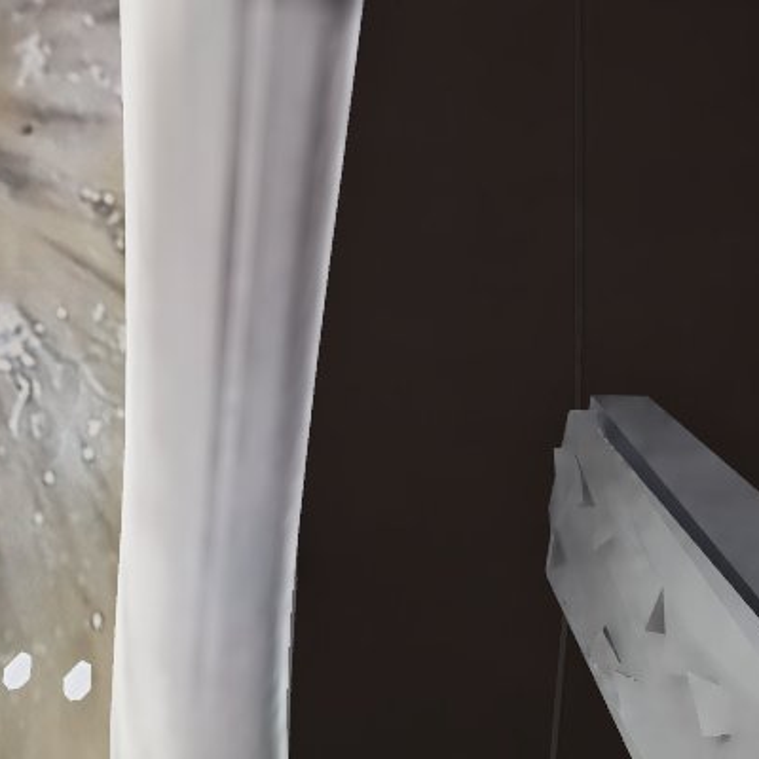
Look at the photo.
Operator: wrist camera vertical offset from the gripper's centerline to the spot at 657,312
Tell me briefly.
Robot: 0.1 in up in the wrist view.
Operator: Distance from the jaw tips to the spot at 657,312 along the approach axis? Tell me briefly.
Robot: That'd be 1.5 in.
Operator: From the jaws, how far left or right is the spot at 657,312? Tell me briefly.
Robot: 1.8 in to the right, approximately.
